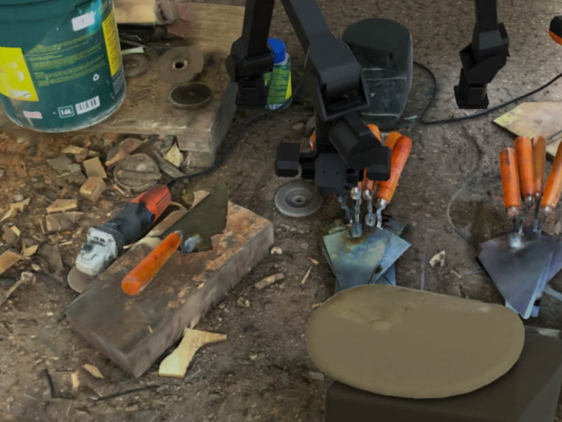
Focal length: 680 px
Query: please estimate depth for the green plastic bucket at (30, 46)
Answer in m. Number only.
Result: 1.27
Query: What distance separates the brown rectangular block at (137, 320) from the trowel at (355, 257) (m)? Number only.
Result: 0.39
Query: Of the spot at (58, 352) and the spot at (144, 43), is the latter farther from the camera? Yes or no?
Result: Yes.
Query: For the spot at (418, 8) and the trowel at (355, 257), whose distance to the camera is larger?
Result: spot at (418, 8)
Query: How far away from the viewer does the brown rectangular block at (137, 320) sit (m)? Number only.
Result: 1.11
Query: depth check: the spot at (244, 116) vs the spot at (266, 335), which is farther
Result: spot at (244, 116)
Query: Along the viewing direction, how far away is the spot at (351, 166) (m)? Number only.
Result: 0.98
